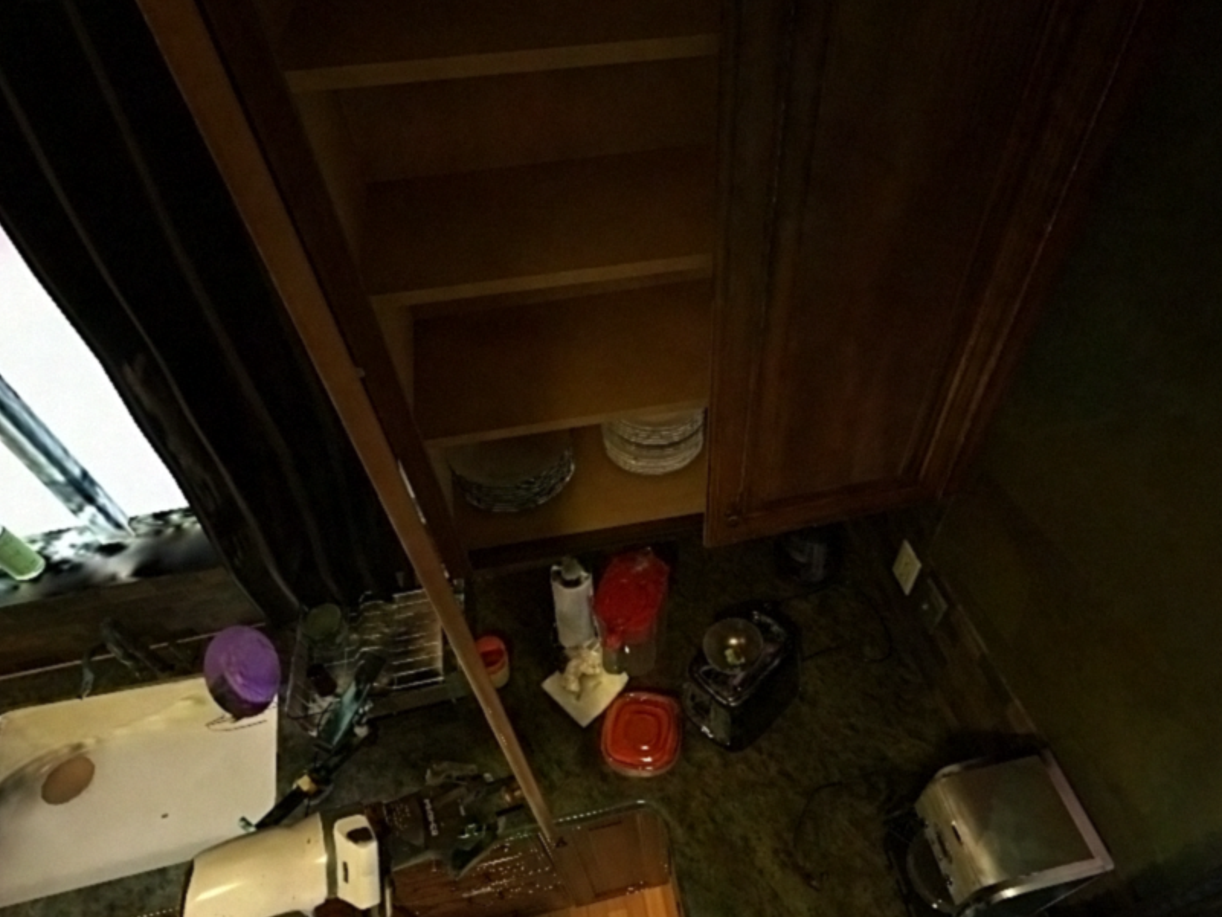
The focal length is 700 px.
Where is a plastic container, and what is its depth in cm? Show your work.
Location: (653, 742)
Edges: (602, 729), (680, 733)
Size in the image = sqrt((680 - 602)^2 + (733 - 729)^2) = 78 px
Actual size: about 16.0 cm
Depth = focal length * actual size / size in the image = 700 * 16.0 / 78 = 143.6 cm
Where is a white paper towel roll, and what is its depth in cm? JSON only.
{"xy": [578, 627], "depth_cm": 158.9}
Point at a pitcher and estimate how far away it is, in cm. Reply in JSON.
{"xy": [638, 662], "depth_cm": 155.9}
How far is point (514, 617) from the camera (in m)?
1.742
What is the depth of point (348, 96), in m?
0.968
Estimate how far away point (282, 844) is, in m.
0.727
